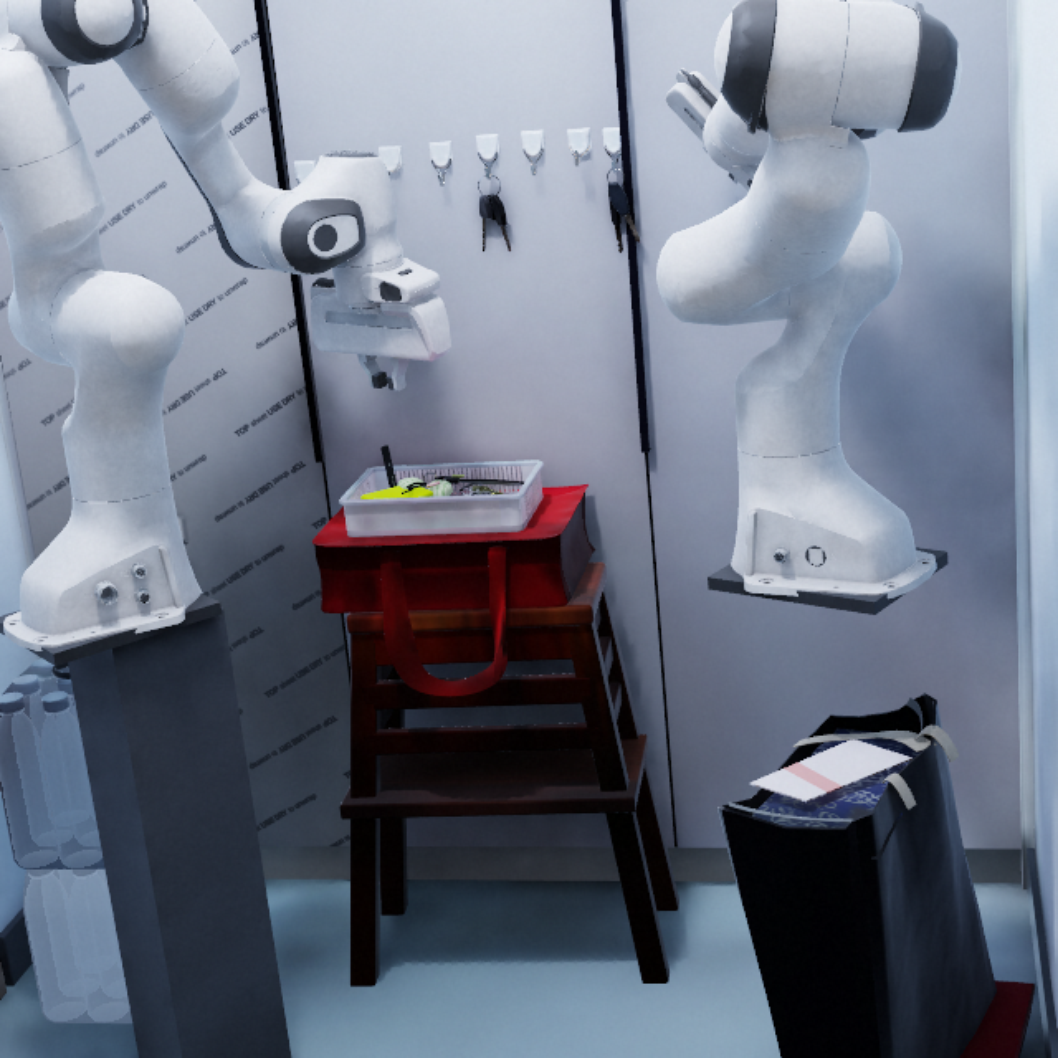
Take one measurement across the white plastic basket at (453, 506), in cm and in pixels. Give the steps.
Real size: about 25.9 cm
Opposite edges: (339, 503), (542, 495)
Apparent size = sqrt((542 - 339)^2 + (503 - 495)^2) = 203 px
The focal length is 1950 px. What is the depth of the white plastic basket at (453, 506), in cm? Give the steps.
Depth = focal length * real size / apparent size = 1950 * 25.9 / 203 = 248.8 cm
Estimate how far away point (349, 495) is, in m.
2.449
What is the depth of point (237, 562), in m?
2.691
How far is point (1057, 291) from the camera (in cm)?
181.9
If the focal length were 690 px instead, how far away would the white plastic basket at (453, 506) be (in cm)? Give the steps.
Depth = focal length * real size / apparent size = 690 * 25.9 / 203 = 88.0 cm
